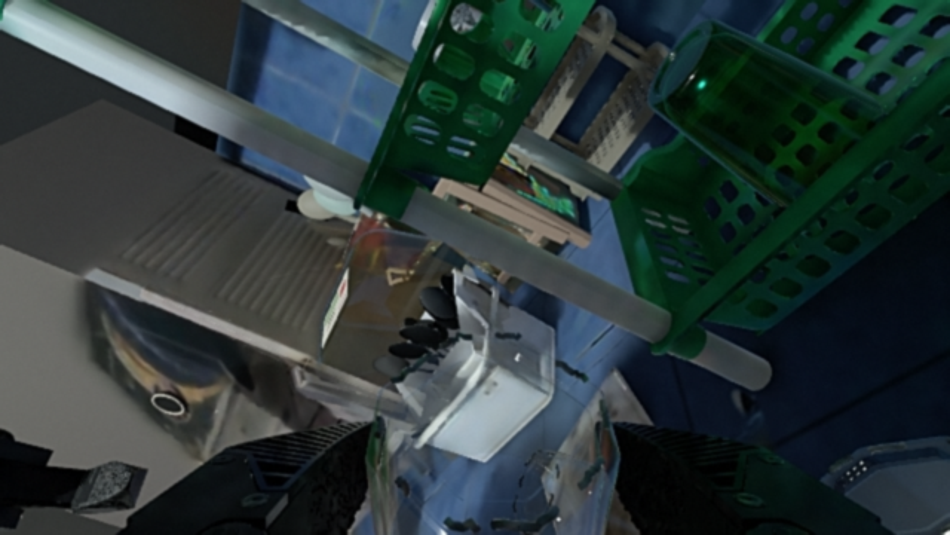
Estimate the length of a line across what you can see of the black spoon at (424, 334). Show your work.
Actual span ≈ 5.2 cm
Edge pixels: (399, 334), (440, 334)
Span in pixels = 440 − 399 = 41 px
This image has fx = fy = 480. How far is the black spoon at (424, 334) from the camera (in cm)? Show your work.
Depth = focal length × actual span / span in pixels = 480 × 5.2 / 41 = 60.9 cm
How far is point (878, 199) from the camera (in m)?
0.240
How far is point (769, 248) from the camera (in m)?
0.246
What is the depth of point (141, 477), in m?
0.351
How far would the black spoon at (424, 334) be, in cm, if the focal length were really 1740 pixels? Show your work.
Depth = focal length × actual span / span in pixels = 1740 × 5.2 / 41 = 220.7 cm
